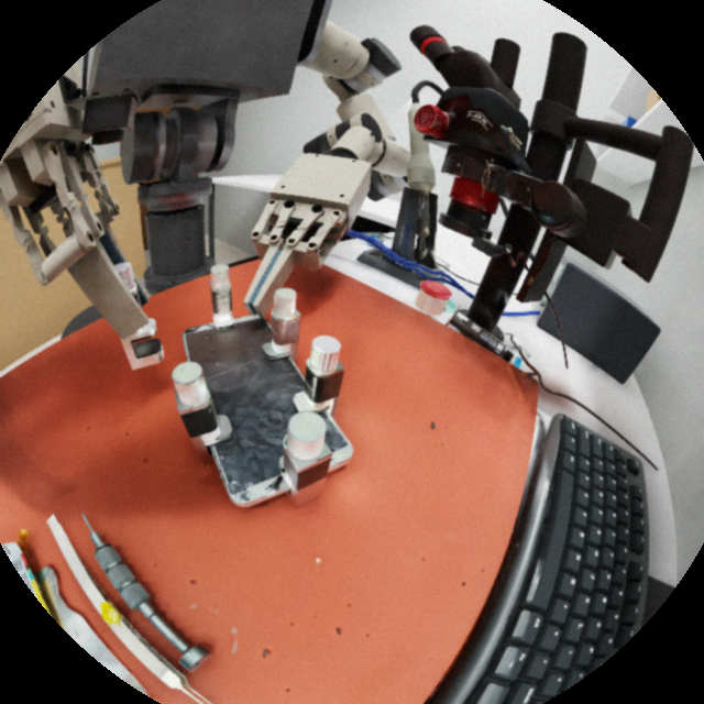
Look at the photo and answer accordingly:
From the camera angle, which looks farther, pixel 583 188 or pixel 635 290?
pixel 635 290

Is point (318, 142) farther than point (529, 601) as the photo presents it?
Yes

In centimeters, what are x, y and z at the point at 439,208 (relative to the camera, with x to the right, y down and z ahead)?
(45.5, -74.7, 125.4)

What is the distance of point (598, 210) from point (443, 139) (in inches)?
6.40

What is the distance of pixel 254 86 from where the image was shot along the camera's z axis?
0.235 metres

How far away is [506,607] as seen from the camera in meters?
0.090

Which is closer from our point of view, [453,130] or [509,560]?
[509,560]

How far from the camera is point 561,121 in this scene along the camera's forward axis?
0.153 metres

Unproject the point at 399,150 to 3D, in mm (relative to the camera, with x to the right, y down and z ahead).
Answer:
(87, -368, 404)

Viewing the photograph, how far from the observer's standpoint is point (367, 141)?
0.916 ft

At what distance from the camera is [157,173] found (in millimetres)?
255

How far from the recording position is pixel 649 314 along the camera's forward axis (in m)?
0.382

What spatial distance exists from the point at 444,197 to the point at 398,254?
1.100m

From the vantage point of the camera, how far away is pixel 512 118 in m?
0.168

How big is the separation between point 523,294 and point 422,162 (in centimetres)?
26.6

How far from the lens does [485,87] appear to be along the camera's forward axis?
0.157m

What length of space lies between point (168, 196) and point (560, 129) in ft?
1.573
